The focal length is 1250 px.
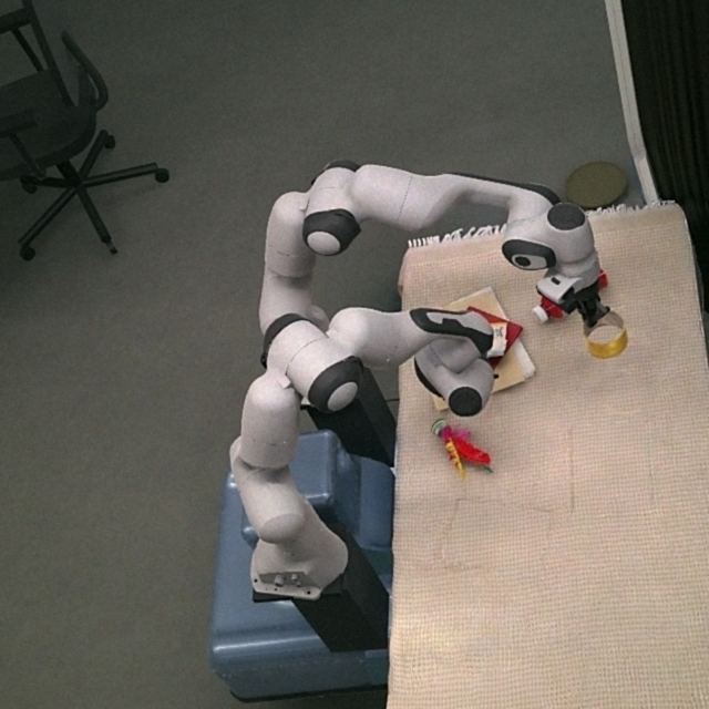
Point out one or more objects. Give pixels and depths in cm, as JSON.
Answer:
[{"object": "beige stationery", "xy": [517, 356], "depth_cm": 292.3}, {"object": "feathered shuttlecock", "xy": [443, 431], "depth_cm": 284.1}, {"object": "yellow tape roll", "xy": [615, 350], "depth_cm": 260.8}, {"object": "round disc", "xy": [597, 180], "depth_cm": 413.2}]

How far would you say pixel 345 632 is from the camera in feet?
9.506

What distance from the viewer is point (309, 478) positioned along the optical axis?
2869 mm

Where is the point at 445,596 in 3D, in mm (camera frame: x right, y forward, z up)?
(193, 2629, -510)

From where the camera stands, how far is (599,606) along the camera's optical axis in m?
2.519

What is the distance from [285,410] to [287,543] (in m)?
0.412

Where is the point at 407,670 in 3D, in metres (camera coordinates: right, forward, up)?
(0.108, 2.559, -0.649)

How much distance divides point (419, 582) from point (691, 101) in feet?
4.154

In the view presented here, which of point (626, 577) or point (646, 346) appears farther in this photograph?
point (646, 346)

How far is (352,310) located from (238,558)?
1.160m

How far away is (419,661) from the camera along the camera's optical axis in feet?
8.406

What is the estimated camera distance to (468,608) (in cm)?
259.9

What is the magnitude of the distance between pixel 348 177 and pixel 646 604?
1.043 meters

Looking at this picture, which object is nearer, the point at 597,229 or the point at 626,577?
the point at 626,577

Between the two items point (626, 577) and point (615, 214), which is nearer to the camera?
point (626, 577)

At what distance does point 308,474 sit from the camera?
2.875m

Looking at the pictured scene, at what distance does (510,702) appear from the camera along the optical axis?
2457mm

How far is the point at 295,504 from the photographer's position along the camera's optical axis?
95.69 inches
